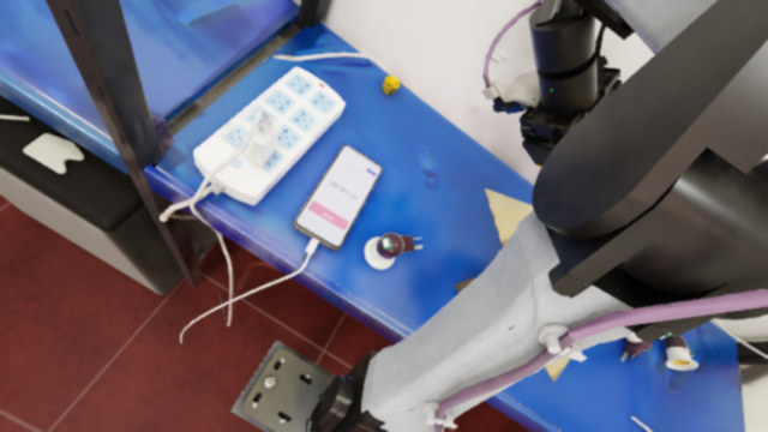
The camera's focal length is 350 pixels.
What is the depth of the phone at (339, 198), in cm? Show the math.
Actual span ≈ 7.2 cm
Edge pixels: (318, 184), (359, 211)
Apparent span = √((359 − 318)² + (211 − 184)²) = 49 px
Depth = focal length × actual span ÷ apparent span = 350 × 7.2 ÷ 49 = 51.4 cm
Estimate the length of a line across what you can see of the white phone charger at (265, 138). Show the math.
Actual span ≈ 6.4 cm
Edge pixels: (254, 163), (275, 118)
Apparent span = √((275 − 254)² + (163 − 118)²) = 50 px
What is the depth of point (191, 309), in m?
1.068
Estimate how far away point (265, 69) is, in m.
0.553
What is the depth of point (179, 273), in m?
1.026
